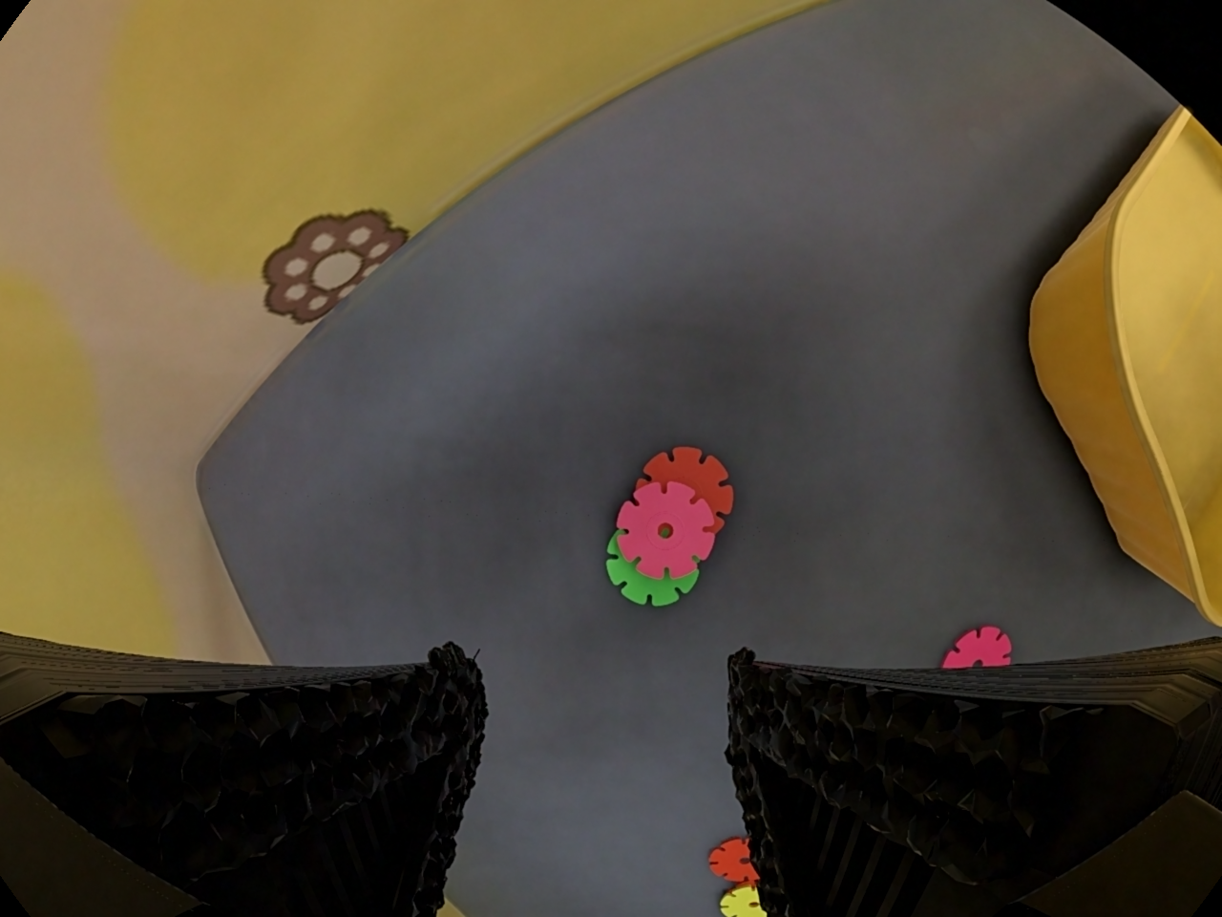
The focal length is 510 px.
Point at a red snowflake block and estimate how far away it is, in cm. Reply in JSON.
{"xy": [721, 501], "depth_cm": 16.9}
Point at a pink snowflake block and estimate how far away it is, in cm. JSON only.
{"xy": [684, 514], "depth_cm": 16.8}
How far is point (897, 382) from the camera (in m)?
0.157
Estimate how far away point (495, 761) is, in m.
0.200
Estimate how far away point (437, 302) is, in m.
0.189
